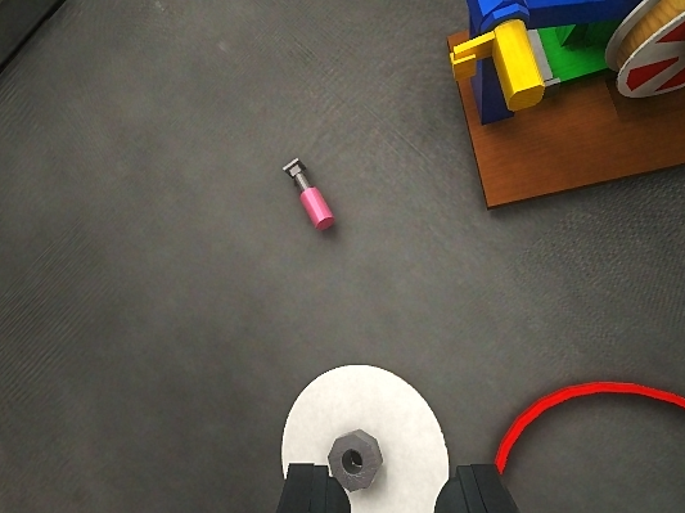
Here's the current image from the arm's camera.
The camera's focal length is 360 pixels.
pointing at the yellow block: required horizontal and vertical move
Measure in mm.

Right: 59mm and up: 104mm

pointing at the handle: required horizontal and vertical move
Measure in mm.

Left: 40mm and up: 31mm

pointing at the spot at pixel <681, 235>: required horizontal and vertical move
Measure in mm.

Right: 164mm and up: 33mm

pointing at the spot at pixel <460, 55>: required horizontal and vertical move
Measure in mm.

Right: 40mm and up: 117mm

How far is the spot at pixel <432, 325> from the end of the gripper fingers, in mm?

125mm

